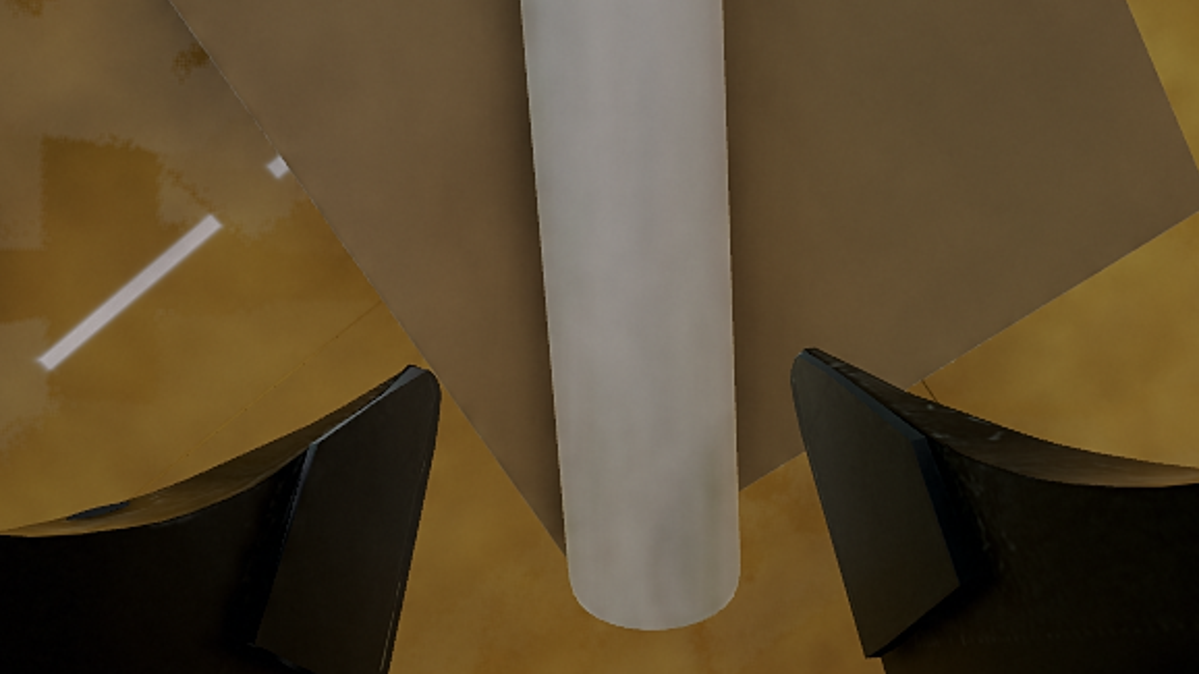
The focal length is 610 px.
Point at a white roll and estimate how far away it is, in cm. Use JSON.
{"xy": [660, 237], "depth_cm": 17.2}
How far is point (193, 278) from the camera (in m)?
0.365
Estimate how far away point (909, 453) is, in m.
0.087
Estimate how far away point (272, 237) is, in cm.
36.4
